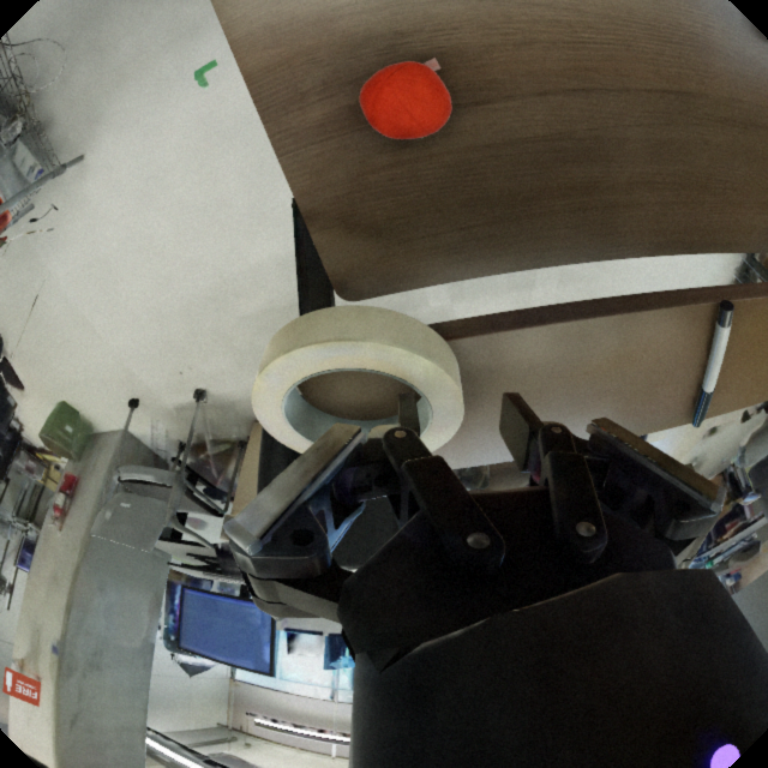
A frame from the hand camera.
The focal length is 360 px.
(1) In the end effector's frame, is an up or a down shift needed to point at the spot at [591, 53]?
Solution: Up.
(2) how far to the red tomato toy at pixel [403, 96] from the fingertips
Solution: 168 mm.
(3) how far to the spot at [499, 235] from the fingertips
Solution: 171 mm.
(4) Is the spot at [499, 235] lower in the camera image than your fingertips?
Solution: No.
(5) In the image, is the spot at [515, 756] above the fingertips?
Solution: No.
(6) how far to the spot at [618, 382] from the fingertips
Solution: 123 mm.
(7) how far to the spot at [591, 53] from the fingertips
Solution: 260 mm.
